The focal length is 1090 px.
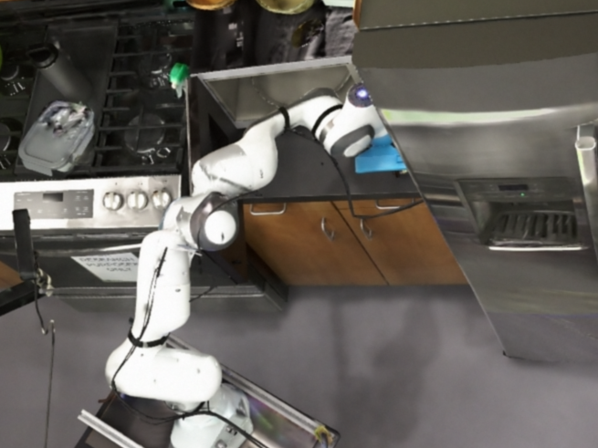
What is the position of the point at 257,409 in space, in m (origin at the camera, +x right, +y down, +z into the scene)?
(-0.096, 0.434, 2.547)

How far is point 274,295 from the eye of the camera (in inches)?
137.66

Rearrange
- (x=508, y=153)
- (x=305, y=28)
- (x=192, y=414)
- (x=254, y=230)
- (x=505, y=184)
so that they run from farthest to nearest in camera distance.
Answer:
(x=254, y=230)
(x=305, y=28)
(x=192, y=414)
(x=505, y=184)
(x=508, y=153)

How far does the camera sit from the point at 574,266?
2.479 m

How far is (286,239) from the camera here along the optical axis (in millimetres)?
3160

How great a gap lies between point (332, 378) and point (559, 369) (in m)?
0.705

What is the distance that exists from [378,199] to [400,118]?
824mm

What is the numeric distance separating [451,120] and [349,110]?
500mm

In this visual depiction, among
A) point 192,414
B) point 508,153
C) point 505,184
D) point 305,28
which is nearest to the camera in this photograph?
point 508,153

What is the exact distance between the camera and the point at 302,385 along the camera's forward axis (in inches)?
137.46

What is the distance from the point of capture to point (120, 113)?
3.029 meters

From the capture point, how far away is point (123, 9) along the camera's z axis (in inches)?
120.88

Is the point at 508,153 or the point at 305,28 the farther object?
the point at 305,28

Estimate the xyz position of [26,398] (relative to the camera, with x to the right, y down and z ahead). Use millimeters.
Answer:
(-951, 607, 3790)

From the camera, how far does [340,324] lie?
3534 millimetres

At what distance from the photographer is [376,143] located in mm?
2500

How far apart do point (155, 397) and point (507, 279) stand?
0.899 m

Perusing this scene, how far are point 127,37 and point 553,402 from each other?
163.1 cm

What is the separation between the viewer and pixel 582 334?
2.928 meters

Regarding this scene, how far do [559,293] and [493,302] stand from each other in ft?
0.670

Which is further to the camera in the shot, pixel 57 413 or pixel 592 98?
pixel 57 413

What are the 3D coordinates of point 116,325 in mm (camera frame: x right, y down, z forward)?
(-637, 353, 3793)
